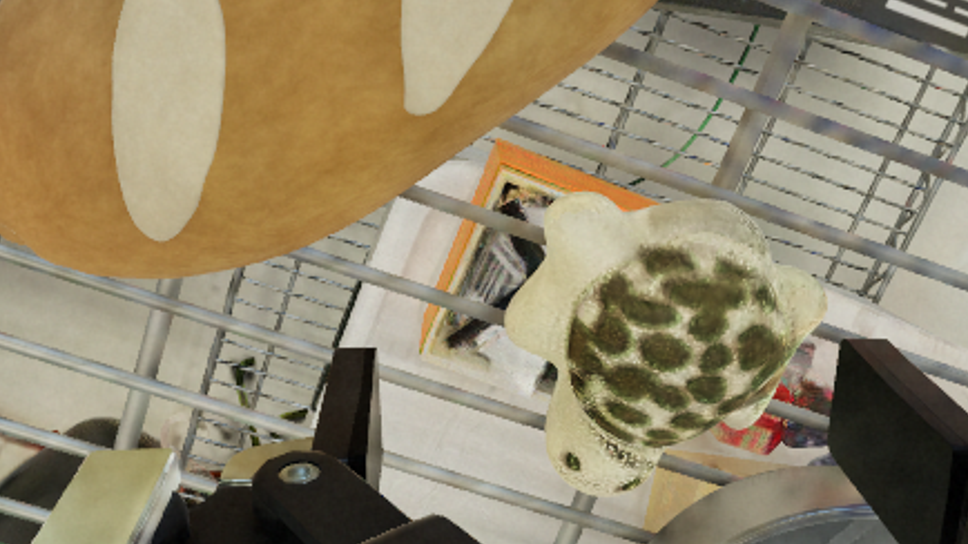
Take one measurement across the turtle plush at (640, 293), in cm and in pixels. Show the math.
Real size ≈ 5.2 cm
Endpoints: (584, 192), (714, 425)
Apparent size = √((714 − 584)² + (425 − 192)²) = 267 px
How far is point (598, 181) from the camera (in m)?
0.62
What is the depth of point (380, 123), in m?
0.14
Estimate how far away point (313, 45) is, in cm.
13.6
